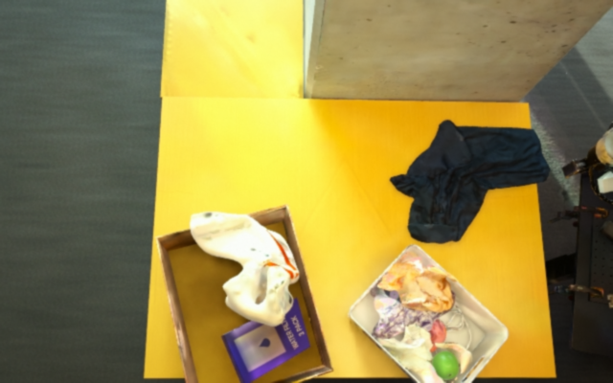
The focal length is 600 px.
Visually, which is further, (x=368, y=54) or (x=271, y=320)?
(x=368, y=54)

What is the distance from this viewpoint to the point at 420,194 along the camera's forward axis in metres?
1.97

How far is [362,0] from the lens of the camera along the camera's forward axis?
58.20 inches

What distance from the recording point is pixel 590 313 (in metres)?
1.87

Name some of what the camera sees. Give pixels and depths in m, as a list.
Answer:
- dark cloth (479, 164): 2.007 m
- white bag (268, 254): 1.564 m
- peach cloth (417, 291): 1.757 m

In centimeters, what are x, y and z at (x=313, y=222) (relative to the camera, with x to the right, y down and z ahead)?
(2.3, 10.0, 193.8)

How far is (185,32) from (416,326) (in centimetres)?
125.2

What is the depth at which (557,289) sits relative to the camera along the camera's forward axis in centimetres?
194.4

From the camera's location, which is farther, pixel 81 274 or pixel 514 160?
pixel 81 274

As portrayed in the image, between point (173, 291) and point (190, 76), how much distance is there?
29.77 inches

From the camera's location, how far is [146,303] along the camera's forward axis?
2.57 metres

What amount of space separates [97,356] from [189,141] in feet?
3.64

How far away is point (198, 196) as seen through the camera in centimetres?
194.4

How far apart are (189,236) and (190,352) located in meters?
0.34

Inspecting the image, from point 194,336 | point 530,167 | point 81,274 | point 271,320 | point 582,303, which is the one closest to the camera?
point 271,320

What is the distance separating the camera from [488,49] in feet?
5.65

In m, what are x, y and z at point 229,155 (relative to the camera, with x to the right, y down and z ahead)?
(-0.254, -0.119, 1.983)

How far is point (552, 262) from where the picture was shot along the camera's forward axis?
2.27m
